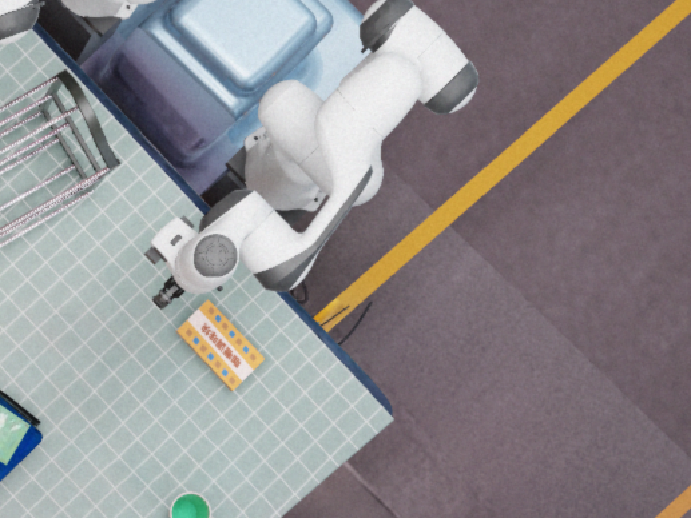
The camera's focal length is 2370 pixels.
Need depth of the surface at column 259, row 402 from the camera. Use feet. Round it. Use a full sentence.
In this image, the depth of the surface at column 259, row 402 is roughly 14 feet.
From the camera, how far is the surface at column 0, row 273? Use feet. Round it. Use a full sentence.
As far as I can tell, the surface at column 0, row 273 is 14 feet from the camera.
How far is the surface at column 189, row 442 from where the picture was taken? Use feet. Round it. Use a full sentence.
As far as I can tell, the surface at column 189, row 442 is 14 feet from the camera.
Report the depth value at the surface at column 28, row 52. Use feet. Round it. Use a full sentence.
As far as I can tell, the surface at column 28, row 52 is 14 feet from the camera.
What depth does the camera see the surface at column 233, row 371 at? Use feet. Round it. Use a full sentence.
The camera sees the surface at column 233, row 371 at a depth of 14 feet.
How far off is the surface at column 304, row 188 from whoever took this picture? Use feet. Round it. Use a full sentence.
The range from the camera to the surface at column 304, row 188 is 14 feet.
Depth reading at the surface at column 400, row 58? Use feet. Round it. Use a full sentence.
The camera sees the surface at column 400, row 58 at a depth of 12 feet.
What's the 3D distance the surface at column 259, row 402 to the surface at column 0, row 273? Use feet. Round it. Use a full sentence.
Going straight from the surface at column 259, row 402 to the surface at column 0, row 273 covers 2 feet.
